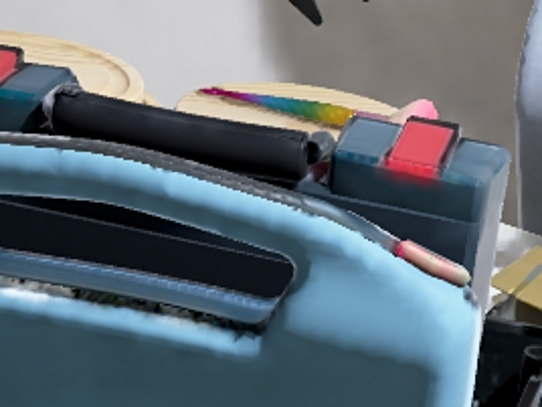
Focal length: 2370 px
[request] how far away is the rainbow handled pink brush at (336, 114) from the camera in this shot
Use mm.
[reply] 1827 millimeters
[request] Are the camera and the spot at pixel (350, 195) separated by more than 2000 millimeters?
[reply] no
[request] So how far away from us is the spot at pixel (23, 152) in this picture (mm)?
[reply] 1054 millimeters
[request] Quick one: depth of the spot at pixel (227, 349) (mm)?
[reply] 1057 millimeters
